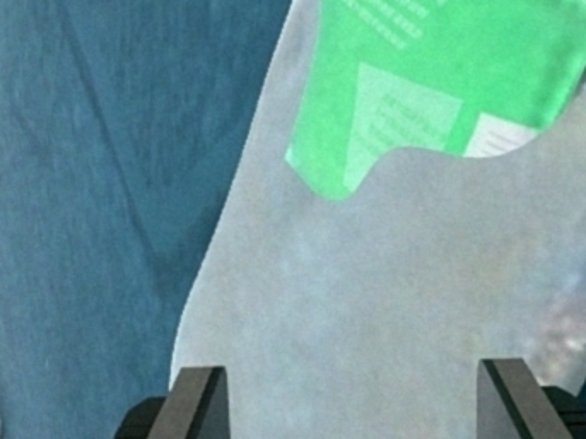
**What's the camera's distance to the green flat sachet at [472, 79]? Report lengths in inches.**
Roughly 8.9 in.

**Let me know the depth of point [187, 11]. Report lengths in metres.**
Close to 0.400 m.

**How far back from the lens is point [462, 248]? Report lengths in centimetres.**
About 23.9 cm.

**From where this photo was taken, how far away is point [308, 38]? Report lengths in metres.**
Somewhere near 0.299 m.

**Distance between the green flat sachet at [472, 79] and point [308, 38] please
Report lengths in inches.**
They're about 3.3 in apart.

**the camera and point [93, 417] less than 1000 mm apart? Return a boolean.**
true

